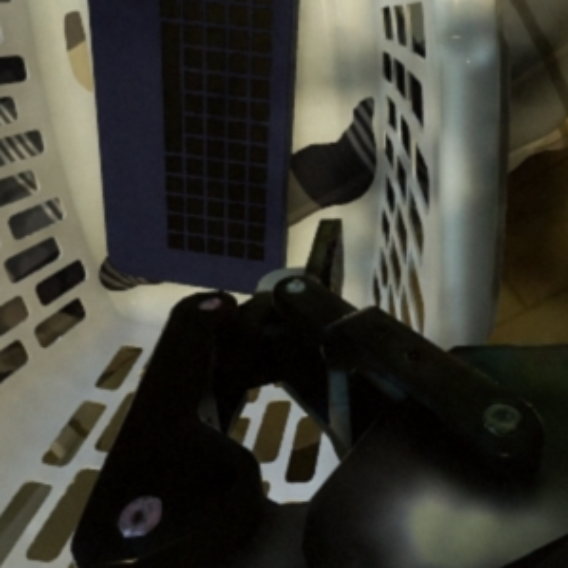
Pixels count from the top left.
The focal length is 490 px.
<question>Please tell me whether the surface at [154, 422] or the surface at [437, 57] is farther from the camera.</question>
<answer>The surface at [437, 57] is deeper.</answer>
<question>Farther one, the surface at [61, 151] or the surface at [426, 468]?</question>
<answer>The surface at [61, 151] is further.</answer>
<question>Distance, the surface at [61, 151] to the surface at [426, 468] in inches?</question>
<answer>Just about 19.4 inches.</answer>
<question>In three-dimensional space, how far apart are the surface at [437, 57] and the surface at [198, 538] in inches?</question>
<answer>Looks like 5.5 inches.</answer>
<question>How far does the camera sit from the surface at [198, 538] in inches?</question>
<answer>Around 3.0 inches.</answer>
<question>Checking: how far is the surface at [154, 422] from the surface at [494, 164] in inches?</question>
<answer>Just about 5.1 inches.</answer>
<question>Work out how far the surface at [494, 164] is from the camera's viewpoint. In inches, please.</question>
<answer>About 6.2 inches from the camera.</answer>
